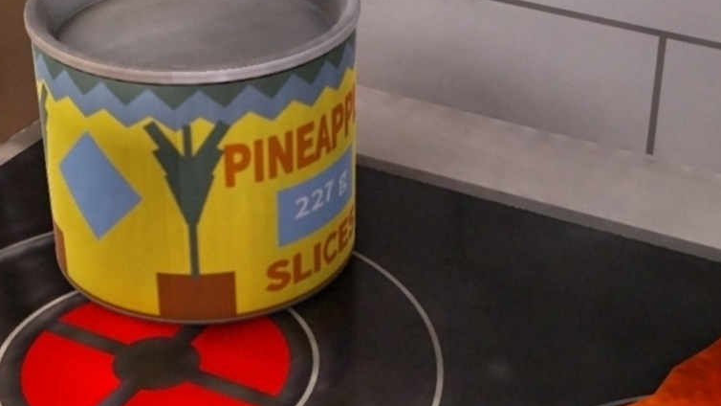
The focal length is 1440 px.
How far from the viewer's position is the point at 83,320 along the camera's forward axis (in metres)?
0.28

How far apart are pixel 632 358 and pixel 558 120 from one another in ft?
0.34

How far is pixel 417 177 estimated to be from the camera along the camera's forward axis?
13.02 inches

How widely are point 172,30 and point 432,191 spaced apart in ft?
0.24

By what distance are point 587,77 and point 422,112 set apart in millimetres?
45

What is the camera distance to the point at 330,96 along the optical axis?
272mm

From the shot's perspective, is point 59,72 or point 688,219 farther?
point 688,219

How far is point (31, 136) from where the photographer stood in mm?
346

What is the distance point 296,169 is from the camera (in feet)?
0.89

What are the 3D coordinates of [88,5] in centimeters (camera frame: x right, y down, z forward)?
(-5.6, -4.0, 29.6)

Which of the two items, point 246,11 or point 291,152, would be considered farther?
point 246,11

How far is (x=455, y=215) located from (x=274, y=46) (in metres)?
0.06

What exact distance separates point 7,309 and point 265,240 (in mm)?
54

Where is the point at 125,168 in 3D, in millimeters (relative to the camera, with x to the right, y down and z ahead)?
(-43, -6, 265)

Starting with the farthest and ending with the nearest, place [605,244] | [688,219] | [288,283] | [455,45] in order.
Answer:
[455,45], [688,219], [605,244], [288,283]

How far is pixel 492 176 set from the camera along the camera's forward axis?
346 millimetres

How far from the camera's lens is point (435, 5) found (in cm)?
36.6

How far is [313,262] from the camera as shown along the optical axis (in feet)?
0.94

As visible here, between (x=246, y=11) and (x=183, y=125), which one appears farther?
(x=246, y=11)

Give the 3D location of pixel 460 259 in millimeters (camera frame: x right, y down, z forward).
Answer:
(21, 12, 302)

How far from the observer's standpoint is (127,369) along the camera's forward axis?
10.59 inches

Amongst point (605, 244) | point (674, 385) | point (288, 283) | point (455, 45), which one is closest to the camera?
point (674, 385)
